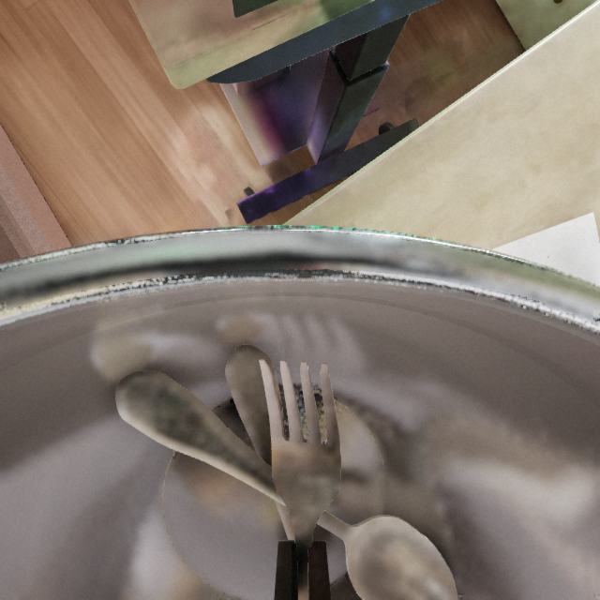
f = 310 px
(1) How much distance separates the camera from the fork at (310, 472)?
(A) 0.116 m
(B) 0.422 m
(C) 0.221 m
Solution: A
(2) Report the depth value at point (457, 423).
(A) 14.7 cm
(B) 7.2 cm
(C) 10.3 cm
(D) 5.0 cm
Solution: A
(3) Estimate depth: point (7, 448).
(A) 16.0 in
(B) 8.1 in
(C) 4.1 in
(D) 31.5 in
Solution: C
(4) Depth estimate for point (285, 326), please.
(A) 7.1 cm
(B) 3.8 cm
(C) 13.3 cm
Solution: C
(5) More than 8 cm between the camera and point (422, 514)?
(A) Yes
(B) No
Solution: A
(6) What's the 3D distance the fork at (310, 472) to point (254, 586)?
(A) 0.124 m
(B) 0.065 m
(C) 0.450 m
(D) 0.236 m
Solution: A
